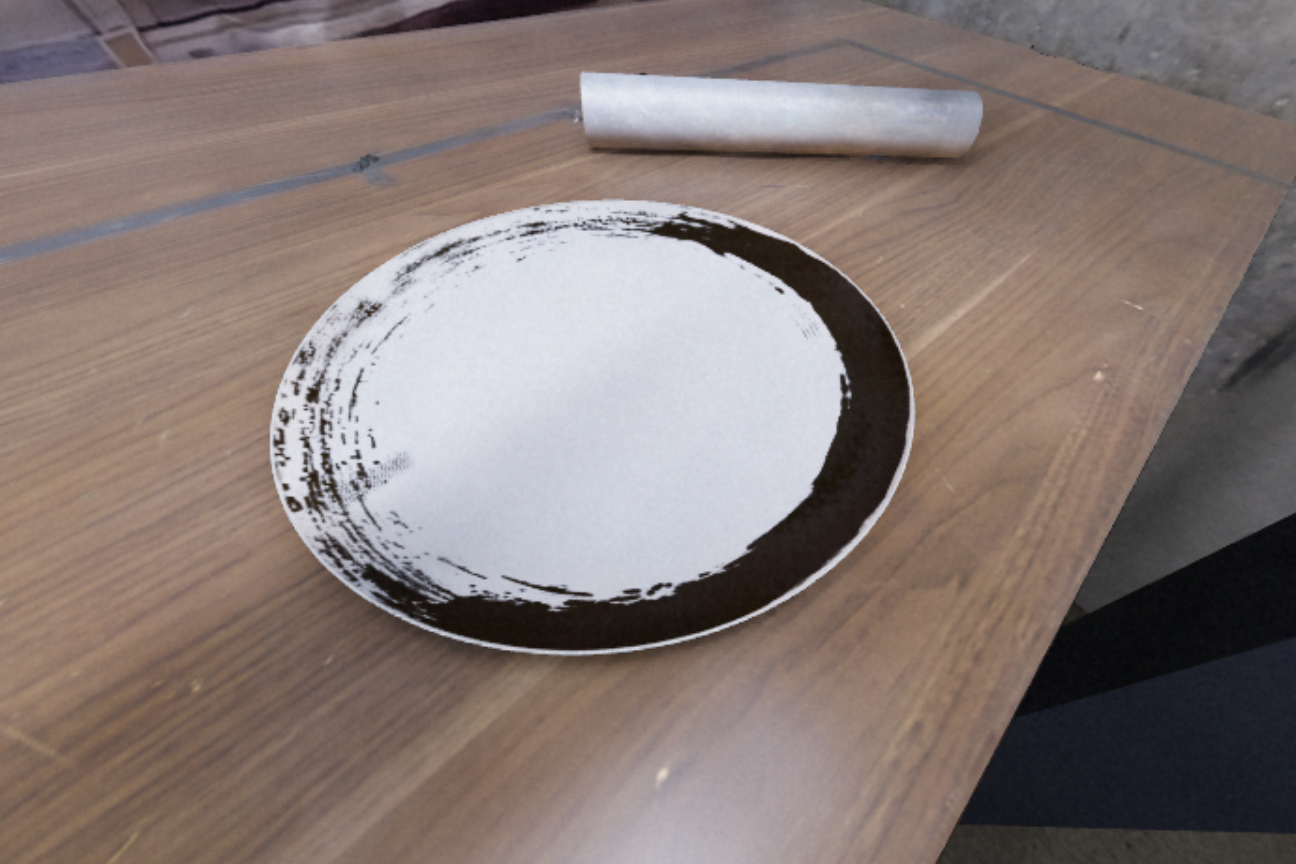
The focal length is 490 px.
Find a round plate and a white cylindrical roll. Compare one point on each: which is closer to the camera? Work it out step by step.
Round plate: at (531, 458), depth ≈ 19.3 cm
White cylindrical roll: at (835, 124), depth ≈ 36.6 cm
Depths: 19.3 < 36.6
Answer: round plate
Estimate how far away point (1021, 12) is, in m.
0.657
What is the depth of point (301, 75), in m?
0.417
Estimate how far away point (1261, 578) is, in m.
0.358
